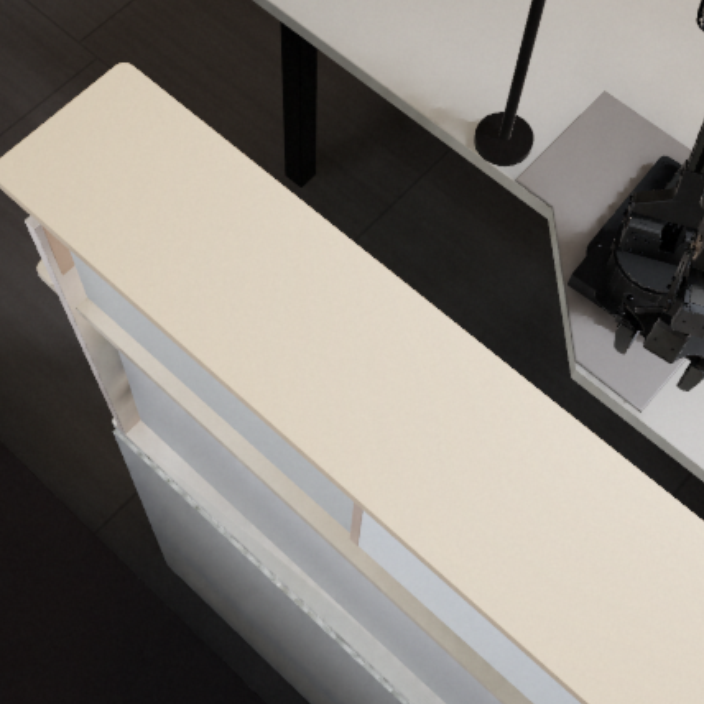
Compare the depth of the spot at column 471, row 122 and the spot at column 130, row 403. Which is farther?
the spot at column 471, row 122

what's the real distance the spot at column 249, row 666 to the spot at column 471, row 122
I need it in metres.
0.76 meters

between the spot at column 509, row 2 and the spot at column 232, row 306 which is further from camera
the spot at column 509, row 2

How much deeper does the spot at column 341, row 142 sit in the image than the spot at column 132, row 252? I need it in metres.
1.18 meters

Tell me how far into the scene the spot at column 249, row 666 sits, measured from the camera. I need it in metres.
1.62 meters

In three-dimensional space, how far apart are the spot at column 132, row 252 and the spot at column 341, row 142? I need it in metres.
1.21 meters

